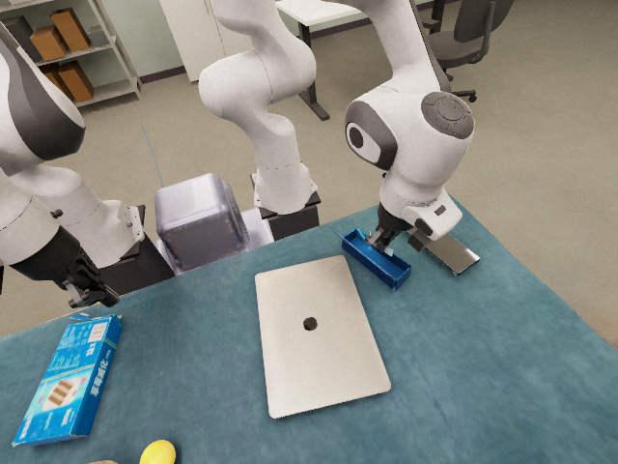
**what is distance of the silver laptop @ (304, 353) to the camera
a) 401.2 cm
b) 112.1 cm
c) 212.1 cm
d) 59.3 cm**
d

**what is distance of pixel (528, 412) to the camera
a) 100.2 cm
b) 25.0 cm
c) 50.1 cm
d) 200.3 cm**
c

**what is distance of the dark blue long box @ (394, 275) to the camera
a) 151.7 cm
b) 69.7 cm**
b

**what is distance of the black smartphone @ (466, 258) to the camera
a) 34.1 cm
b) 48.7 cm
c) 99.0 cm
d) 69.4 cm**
d

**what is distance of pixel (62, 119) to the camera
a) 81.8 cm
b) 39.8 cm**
b

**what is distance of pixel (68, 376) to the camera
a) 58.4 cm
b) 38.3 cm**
a

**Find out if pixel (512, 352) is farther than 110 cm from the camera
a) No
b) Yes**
a

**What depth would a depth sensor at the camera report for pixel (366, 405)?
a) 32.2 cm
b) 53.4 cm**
b

